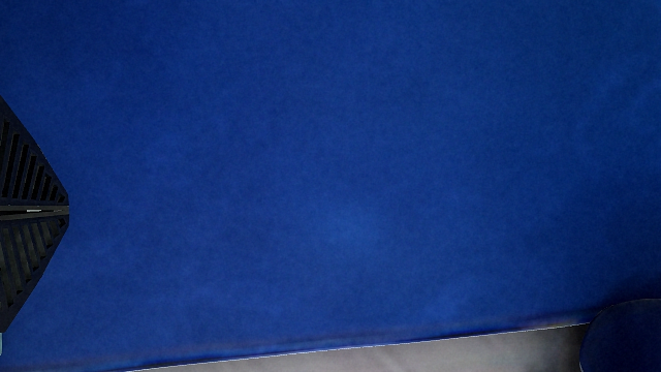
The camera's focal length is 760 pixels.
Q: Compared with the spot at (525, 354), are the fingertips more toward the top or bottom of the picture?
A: The fingertips are nearer the top of the picture than the spot at (525, 354).
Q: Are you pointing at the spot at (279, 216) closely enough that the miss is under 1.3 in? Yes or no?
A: no
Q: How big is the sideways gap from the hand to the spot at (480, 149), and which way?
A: 5.4 in right, roughly.
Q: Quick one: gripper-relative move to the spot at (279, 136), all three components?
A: 2.5 in right, 1.0 in up and 2.5 in forward, gripper frame.
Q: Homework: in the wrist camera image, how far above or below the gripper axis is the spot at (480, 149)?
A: Jog 0.9 in up.
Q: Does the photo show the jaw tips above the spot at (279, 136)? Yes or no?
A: No.
